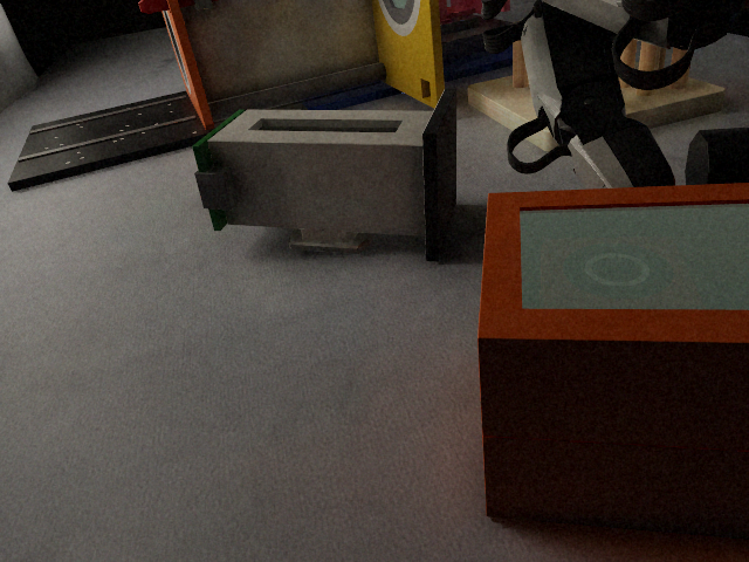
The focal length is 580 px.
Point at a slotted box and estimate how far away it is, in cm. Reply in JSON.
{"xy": [270, 178], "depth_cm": 23.3}
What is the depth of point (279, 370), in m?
0.187
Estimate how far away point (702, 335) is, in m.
0.098
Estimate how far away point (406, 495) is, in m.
0.142
